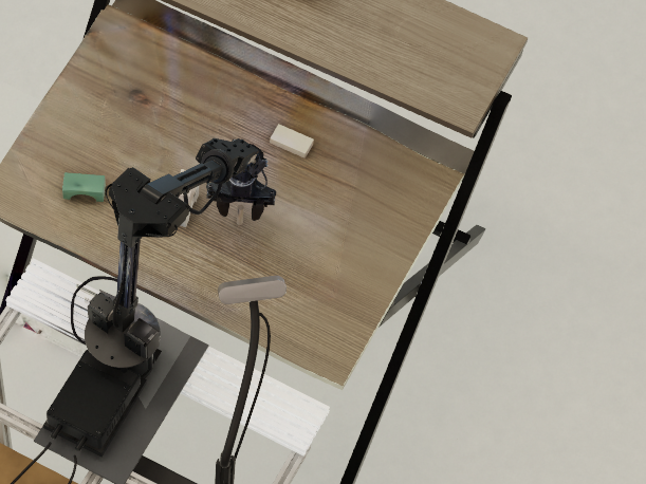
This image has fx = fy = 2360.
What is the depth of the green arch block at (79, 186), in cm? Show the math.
True size ≈ 6.2 cm
Edge pixels: (63, 185), (104, 188)
Apparent size = √((104 − 63)² + (188 − 185)²) = 41 px
Depth = focal length × true size ÷ apparent size = 2360 × 6.2 ÷ 41 = 356.9 cm
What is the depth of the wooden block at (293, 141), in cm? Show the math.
True size ≈ 6.1 cm
Edge pixels: (273, 133), (309, 148)
Apparent size = √((309 − 273)² + (148 − 133)²) = 39 px
Depth = focal length × true size ÷ apparent size = 2360 × 6.1 ÷ 39 = 369.1 cm
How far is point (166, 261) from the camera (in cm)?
351.9
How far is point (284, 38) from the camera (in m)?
3.565
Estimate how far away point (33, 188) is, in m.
3.574
